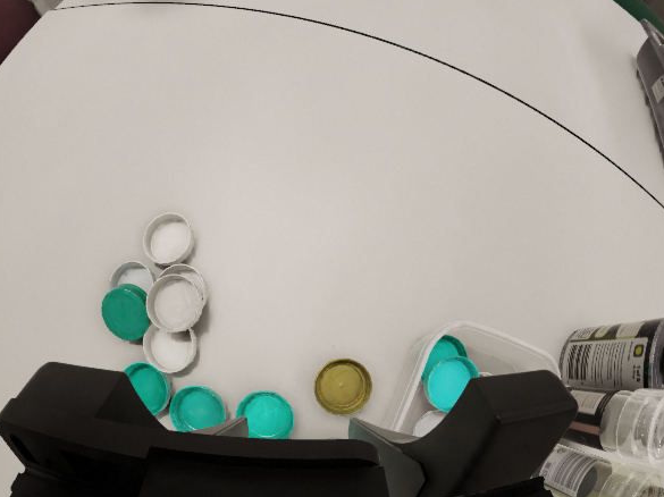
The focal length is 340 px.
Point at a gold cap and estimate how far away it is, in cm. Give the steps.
Pixel: (338, 379)
Edge pixels: (314, 387), (372, 387)
Size in pixels = 372 − 314 = 58 px
Physical size ≈ 4.1 cm
Depth = focal length × physical size ÷ size in pixels = 340 × 4.1 ÷ 58 = 24.0 cm
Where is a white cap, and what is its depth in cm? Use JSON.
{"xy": [158, 239], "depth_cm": 24.7}
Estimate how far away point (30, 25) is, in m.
0.544
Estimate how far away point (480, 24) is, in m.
0.318
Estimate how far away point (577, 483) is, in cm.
14.9
